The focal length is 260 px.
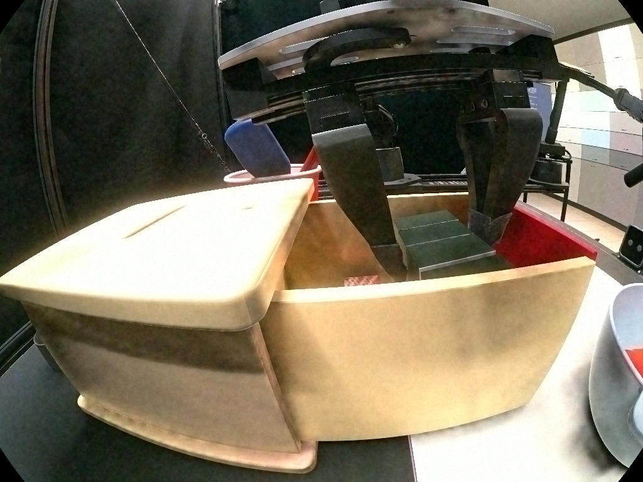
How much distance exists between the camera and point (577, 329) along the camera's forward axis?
0.124 m

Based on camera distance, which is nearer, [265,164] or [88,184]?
[265,164]

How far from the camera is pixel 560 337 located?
0.234 feet

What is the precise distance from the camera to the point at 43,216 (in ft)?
0.662

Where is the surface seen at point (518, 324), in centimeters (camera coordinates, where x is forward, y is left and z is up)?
(6.8, -6.6, -2.8)

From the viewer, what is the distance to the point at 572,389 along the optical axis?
0.280 ft

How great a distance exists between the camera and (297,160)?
0.789 metres

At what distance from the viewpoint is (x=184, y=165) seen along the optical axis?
1.798 feet

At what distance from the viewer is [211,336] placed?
65mm

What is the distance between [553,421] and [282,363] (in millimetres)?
144

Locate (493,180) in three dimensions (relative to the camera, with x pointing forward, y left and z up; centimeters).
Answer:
(9.3, -7.3, 2.6)

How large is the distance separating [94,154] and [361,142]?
432 millimetres

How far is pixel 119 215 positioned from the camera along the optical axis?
0.158 metres

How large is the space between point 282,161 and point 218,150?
24.56 inches

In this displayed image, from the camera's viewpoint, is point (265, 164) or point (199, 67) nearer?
point (265, 164)

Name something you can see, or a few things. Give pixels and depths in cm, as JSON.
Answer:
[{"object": "wooden drawer box", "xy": [175, 332], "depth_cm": 6.6}]

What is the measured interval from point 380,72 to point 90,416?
25.6cm
